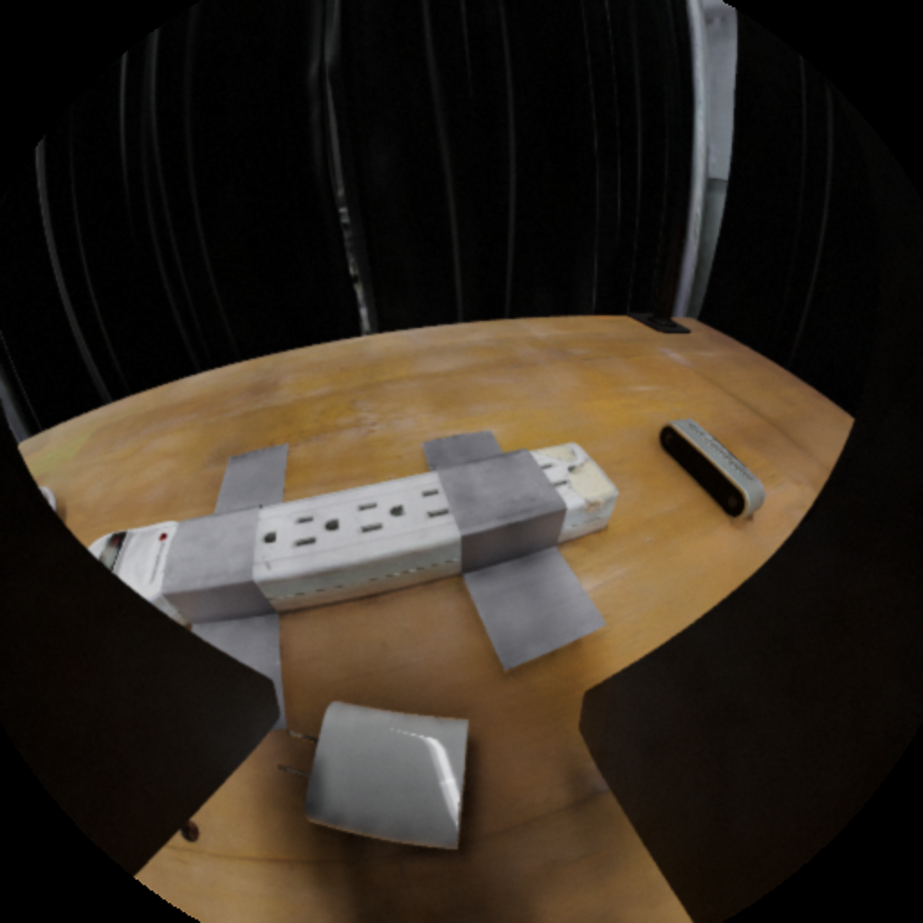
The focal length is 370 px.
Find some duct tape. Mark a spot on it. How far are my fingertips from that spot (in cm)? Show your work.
Where the fingertips would meet: at (423, 716), depth ~ 6.8 cm
Duct tape: at (529, 511), depth ~ 14.7 cm
Ahead = object depth - fingertip depth = 14.7 - 6.8 = 7.9 cm
Right of the fingertips ~ 3.6 cm
Down from the fingertips ~ -3.7 cm
Total distance = sqrt(ahead**2 + right**2 + down**2) = sqrt(7.9**2 + 3.6**2 + (-3.7)**2) = 9.4 cm
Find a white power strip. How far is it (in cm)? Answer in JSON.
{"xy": [374, 545], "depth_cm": 13.6}
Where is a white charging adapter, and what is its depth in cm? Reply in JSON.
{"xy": [363, 786], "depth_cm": 6.7}
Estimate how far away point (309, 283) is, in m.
0.387
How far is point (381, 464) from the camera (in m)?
0.219
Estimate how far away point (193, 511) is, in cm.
18.5
